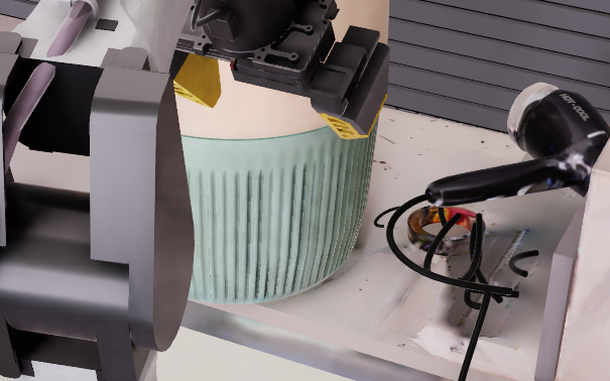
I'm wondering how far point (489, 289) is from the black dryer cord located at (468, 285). About 18 mm apart.
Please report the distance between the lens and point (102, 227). Around 515 mm.
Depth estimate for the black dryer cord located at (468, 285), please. The depth is 1070 mm.
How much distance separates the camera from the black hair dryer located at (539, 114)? Maybe 1222 mm.
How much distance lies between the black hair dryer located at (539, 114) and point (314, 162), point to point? Approximately 249 mm.
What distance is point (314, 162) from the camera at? It's roughly 1101 mm from the lens.
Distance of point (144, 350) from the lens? 561 mm, roughly.
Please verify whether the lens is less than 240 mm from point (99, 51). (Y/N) N
